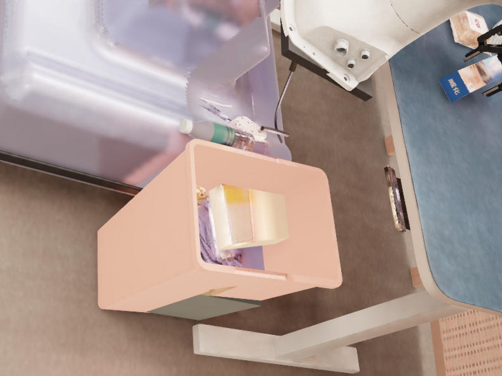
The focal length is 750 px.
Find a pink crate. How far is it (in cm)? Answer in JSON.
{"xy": [159, 268], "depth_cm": 149.2}
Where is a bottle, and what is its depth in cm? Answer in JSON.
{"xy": [246, 143], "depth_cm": 155.5}
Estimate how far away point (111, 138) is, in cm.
147.3
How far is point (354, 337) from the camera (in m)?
1.787
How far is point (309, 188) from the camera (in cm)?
171.2
